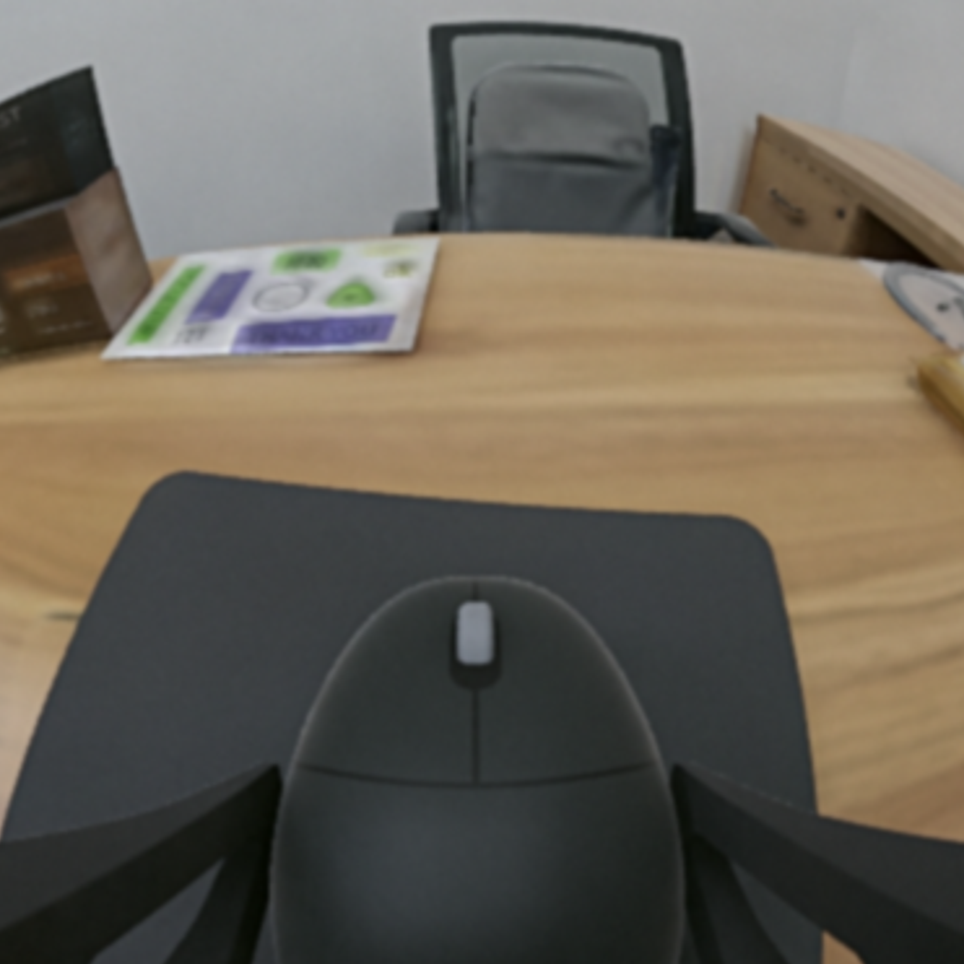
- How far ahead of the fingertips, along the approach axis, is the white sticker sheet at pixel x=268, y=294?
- Looks like 24.2 cm.
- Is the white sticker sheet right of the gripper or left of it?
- left
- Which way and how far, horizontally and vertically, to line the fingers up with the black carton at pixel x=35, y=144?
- It needs 25.4 cm to the left and 22.0 cm up.
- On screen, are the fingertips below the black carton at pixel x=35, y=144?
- Yes.
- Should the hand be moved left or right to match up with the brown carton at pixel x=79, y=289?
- Left, judging by the image.
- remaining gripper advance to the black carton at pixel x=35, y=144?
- The black carton at pixel x=35, y=144 is 14.3 cm ahead.
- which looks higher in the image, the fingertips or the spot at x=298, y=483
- The spot at x=298, y=483 is higher in the image.
